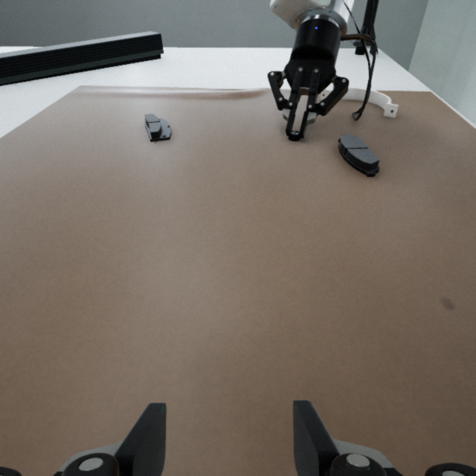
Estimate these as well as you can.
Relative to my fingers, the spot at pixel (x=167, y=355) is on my left.
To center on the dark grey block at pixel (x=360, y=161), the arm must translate right.
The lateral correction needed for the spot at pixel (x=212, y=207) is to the left.
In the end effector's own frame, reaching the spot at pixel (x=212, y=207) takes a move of 2.8 cm to the left, 13.3 cm up and 26.1 cm forward.
